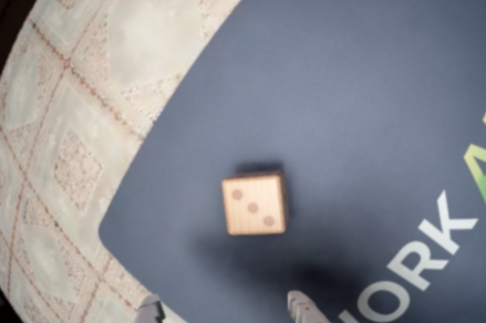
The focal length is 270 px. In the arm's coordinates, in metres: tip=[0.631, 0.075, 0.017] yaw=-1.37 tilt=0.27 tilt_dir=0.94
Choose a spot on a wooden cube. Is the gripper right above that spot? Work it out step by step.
Wooden cube: pixel (261, 195)
Where the gripper would land: (273, 257)
Error right in the picture ≈ -0.002 m
Error up in the picture ≈ 0.046 m
Picture right, in the arm's axes = (cos(yaw), sin(yaw)) = (cos(-1.37), sin(-1.37)) = (0.199, -0.980)
Picture up, in the arm's axes = (-sin(yaw), cos(yaw)) = (0.980, 0.199)
Move = error right × picture right + error up × picture up = -0.002 × (0.199, -0.980) + 0.046 × (0.980, 0.199) = (0.045, 0.011) m
Target = tip + move = (0.631, 0.075) + (0.045, 0.011) = (0.676, 0.086) m
Length of the move = √(0.045² + 0.011²) = 0.046 m
Lined up (within 0.02 m)? 0.046 ≥ 0.02, so no
